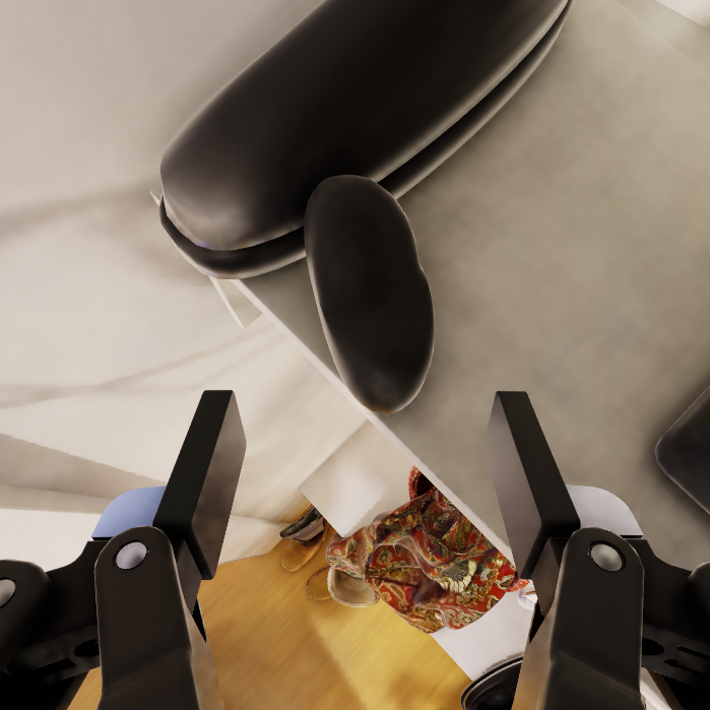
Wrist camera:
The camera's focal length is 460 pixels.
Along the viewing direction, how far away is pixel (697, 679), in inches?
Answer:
From where the picture was taken, pixel (697, 679) is about 3.0 in away.
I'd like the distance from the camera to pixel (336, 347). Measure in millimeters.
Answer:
In camera coordinates, pixel (336, 347) has a depth of 159 mm.
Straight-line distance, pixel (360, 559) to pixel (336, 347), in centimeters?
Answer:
The Euclidean distance from pixel (360, 559) to pixel (336, 347) measures 100.4 cm.
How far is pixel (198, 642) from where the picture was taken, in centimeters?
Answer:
Measured from the camera, pixel (198, 642) is 7.5 cm away.
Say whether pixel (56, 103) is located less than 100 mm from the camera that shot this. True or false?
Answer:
false
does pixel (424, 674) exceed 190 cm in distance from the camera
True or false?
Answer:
false
